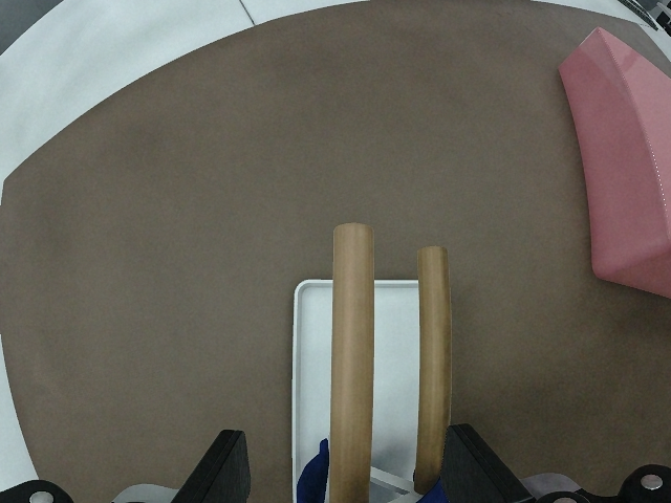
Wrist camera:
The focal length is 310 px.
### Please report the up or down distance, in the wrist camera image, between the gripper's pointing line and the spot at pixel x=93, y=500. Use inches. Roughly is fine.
Down 8 inches.

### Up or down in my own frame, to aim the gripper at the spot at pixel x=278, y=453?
Down.

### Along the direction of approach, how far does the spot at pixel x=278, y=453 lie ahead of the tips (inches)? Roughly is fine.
About 5 inches.

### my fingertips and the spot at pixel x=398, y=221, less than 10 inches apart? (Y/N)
Y.

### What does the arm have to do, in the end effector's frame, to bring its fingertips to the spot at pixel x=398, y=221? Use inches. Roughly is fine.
Right 2 inches, up 4 inches, forward 7 inches.

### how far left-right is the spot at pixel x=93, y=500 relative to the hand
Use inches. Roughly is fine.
Left 10 inches.

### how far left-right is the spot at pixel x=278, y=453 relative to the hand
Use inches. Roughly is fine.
Left 2 inches.

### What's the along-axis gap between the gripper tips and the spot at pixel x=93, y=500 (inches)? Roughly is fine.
About 5 inches.

